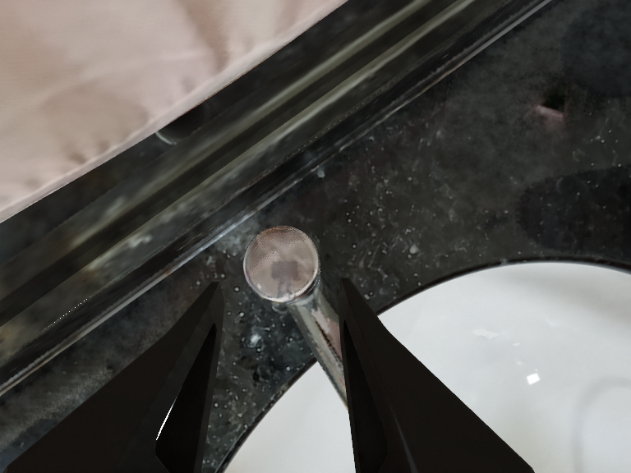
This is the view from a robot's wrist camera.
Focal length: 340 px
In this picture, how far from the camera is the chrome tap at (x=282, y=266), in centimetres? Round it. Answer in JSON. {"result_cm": 13}
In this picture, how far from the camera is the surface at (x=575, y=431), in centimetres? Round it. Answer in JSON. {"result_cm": 33}
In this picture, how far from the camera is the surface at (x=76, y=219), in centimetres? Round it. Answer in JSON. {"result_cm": 12}
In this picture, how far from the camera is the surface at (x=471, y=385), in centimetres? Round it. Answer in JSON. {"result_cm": 36}
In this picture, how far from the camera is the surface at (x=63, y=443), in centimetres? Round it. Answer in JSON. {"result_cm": 6}
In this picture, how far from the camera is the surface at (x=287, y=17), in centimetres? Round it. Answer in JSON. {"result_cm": 8}
